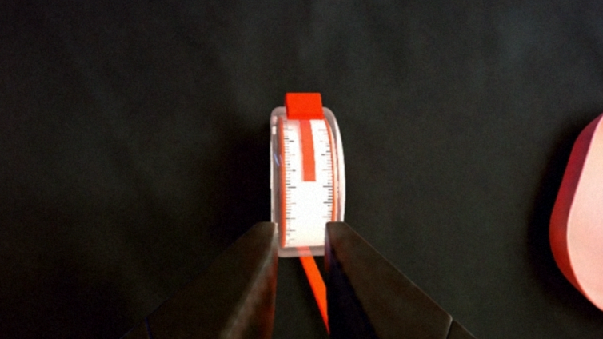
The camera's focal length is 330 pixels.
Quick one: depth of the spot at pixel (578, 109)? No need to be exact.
21 cm

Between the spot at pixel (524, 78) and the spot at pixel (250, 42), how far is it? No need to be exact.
17 cm

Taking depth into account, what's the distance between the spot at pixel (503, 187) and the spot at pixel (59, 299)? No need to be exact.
24 cm

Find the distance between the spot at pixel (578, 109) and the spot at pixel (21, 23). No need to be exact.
31 cm

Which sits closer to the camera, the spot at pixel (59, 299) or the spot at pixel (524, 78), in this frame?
the spot at pixel (59, 299)

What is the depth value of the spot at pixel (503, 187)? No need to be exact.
20 cm

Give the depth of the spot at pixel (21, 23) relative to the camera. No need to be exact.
15 cm

